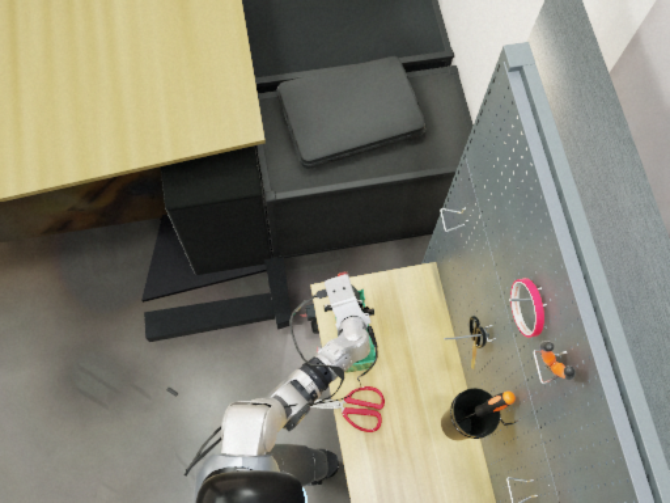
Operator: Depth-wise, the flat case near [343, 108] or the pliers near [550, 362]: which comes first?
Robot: pliers
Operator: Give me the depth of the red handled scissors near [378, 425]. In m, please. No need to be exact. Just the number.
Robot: 1.6
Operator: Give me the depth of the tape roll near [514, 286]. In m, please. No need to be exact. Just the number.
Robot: 1.1
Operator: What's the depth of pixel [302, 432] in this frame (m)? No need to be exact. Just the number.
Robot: 2.2
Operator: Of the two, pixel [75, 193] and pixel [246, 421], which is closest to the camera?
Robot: pixel [246, 421]
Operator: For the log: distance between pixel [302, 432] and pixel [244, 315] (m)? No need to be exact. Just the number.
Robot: 0.4
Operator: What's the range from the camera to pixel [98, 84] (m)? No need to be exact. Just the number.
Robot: 1.9
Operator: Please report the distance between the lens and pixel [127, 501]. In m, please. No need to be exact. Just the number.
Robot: 2.1
